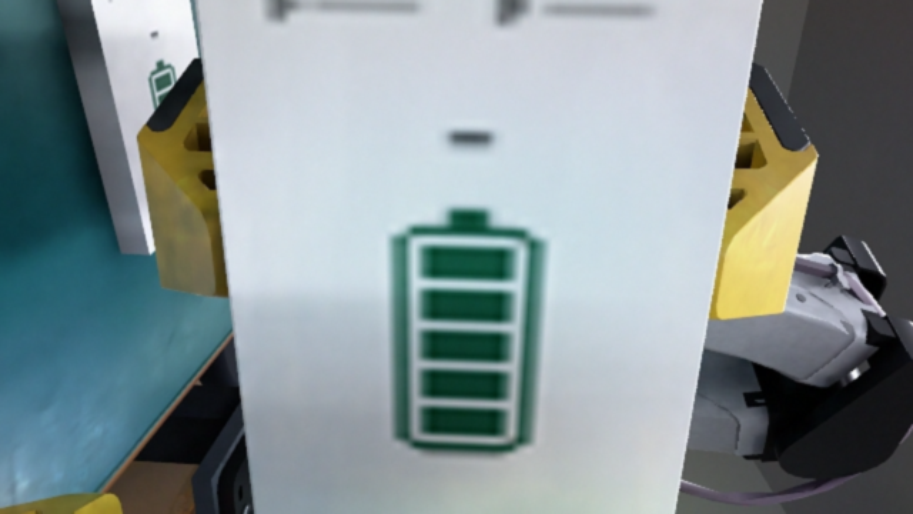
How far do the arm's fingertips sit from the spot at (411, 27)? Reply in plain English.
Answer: The gap from the gripper tips to the spot at (411, 27) is around 72 mm.
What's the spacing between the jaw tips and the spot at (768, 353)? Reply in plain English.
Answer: The straight-line distance between the gripper tips and the spot at (768, 353) is 304 mm.
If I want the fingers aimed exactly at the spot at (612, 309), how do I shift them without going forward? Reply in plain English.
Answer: Aiming the tool tip at the spot at (612, 309) without moving forward requires 26 mm to the right and 25 mm up.
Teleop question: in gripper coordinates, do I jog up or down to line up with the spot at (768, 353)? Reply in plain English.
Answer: For pointing at the spot at (768, 353), the required vertical shift in the gripper frame is down.
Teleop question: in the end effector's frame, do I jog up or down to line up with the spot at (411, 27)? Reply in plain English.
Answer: In the tool frame, the vertical direction toward the spot at (411, 27) is up.
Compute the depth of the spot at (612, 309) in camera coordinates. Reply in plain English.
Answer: The distance between the camera and the spot at (612, 309) comes out to 99 mm.
